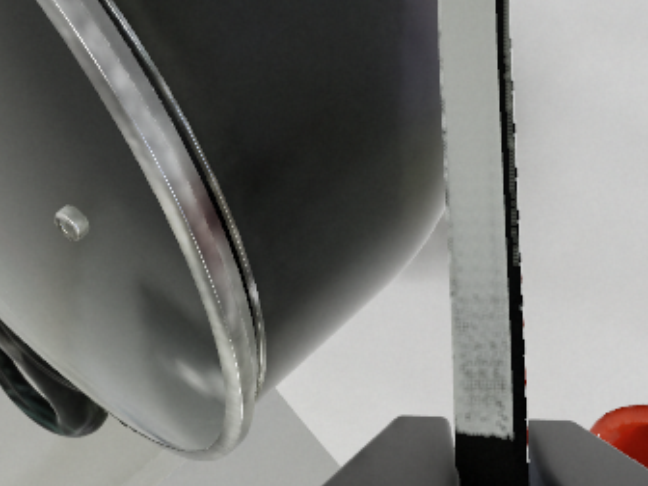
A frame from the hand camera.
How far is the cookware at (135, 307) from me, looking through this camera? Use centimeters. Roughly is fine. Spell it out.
thirty-six centimetres
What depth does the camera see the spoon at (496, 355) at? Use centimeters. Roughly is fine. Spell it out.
eight centimetres
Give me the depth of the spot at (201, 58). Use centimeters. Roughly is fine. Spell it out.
thirty-three centimetres
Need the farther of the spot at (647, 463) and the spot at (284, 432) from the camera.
the spot at (284, 432)
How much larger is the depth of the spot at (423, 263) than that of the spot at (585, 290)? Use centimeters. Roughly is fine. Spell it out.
seven centimetres
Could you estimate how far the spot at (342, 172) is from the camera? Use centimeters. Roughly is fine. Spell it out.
thirty-six centimetres
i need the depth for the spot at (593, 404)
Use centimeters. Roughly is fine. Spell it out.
forty-eight centimetres
